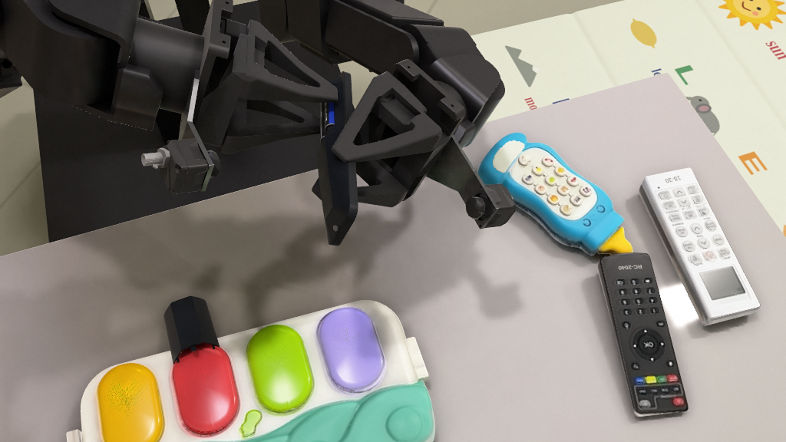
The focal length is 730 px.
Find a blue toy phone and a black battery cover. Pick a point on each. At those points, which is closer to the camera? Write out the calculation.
Blue toy phone: at (523, 169), depth ≈ 71.9 cm
Black battery cover: at (179, 321), depth ≈ 63.3 cm
Comparison: 63.3 < 71.9
Answer: black battery cover
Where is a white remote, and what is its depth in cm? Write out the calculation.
Pixel: (708, 293)
Edge pixels: (660, 173), (733, 318)
Size in the image = √((733 − 660)² + (318 − 173)²) = 162 px
Real size ≈ 15.5 cm
Depth = focal length × real size / size in the image = 730 × 15.5 / 162 = 69.8 cm
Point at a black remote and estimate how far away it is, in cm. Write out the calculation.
Pixel: (642, 371)
Edge pixels: (621, 253), (662, 414)
Size in the image = √((662 − 621)² + (414 − 253)²) = 166 px
Real size ≈ 14.6 cm
Depth = focal length × real size / size in the image = 730 × 14.6 / 166 = 64.2 cm
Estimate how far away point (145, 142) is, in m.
1.417
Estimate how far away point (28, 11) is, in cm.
45.7
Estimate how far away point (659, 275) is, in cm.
70.0
